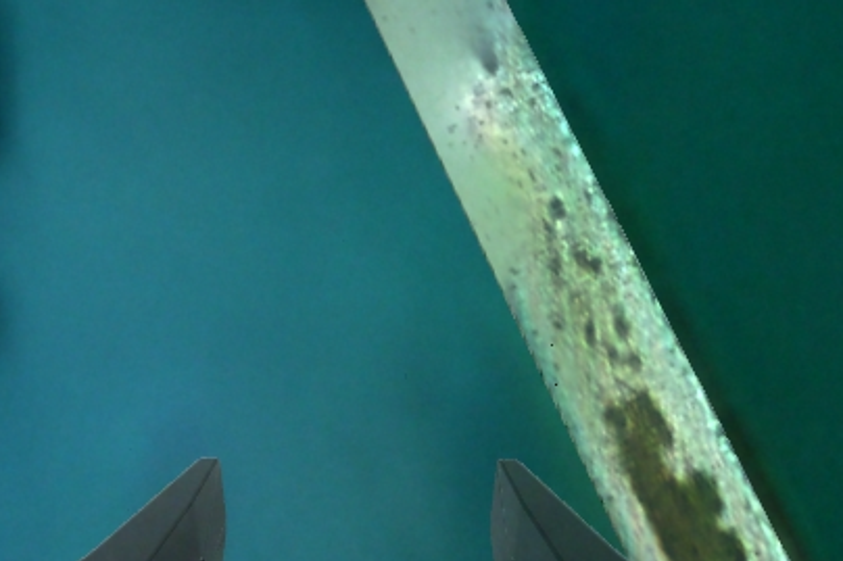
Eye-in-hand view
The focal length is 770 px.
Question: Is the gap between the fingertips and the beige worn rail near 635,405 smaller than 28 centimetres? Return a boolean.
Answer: True

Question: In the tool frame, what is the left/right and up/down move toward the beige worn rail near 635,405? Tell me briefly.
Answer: The gripper should go 7.2 centimetres right and 4.0 centimetres down.

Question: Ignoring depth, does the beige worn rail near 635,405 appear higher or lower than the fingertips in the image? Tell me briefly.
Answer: In the image, the beige worn rail near 635,405 appears higher than the fingertips.

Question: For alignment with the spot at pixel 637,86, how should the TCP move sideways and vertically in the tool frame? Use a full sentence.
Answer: Depth aside, aligning with the spot at pixel 637,86 needs a move of 7.7 centimetres right and 3.1 centimetres up.

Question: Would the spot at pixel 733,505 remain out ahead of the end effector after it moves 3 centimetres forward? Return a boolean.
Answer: True

